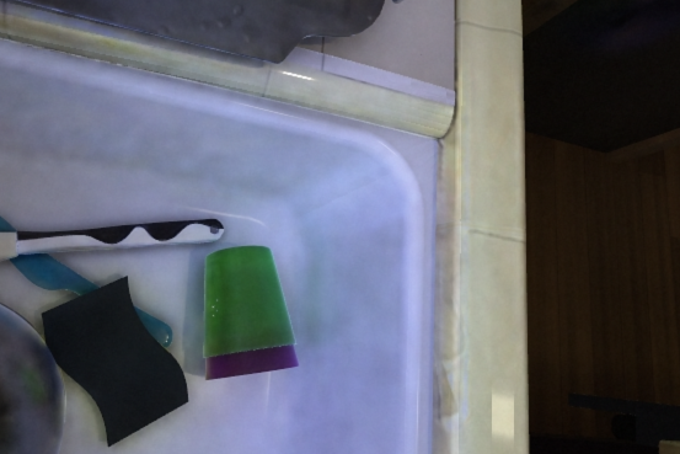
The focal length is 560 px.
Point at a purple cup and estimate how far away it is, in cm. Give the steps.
Position in the image: (276, 361)
Edges: (205, 368), (296, 355)
Apparent span = √((296 − 205)² + (368 − 355)²) = 92 px
Actual span ≈ 7.3 cm
Distance from the camera = focal length × actual span / apparent span = 560 × 7.3 / 92 = 44.4 cm
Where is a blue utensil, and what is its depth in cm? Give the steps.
Position in the image: (44, 263)
Edges: (44, 289), (61, 262)
Apparent span = √((61 − 44)² + (289 − 262)²) = 32 px
Actual span ≈ 2.4 cm
Distance from the camera = focal length × actual span / apparent span = 560 × 2.4 / 32 = 42.0 cm
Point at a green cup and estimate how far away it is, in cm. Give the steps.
Position in the image: (231, 311)
Edges: (234, 247), (249, 350)
Apparent span = √((249 − 234)² + (350 − 247)²) = 104 px
Actual span ≈ 8.3 cm
Distance from the camera = focal length × actual span / apparent span = 560 × 8.3 / 104 = 44.7 cm
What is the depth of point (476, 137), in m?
0.408
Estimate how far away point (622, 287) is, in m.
1.742
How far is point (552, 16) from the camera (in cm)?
111.5
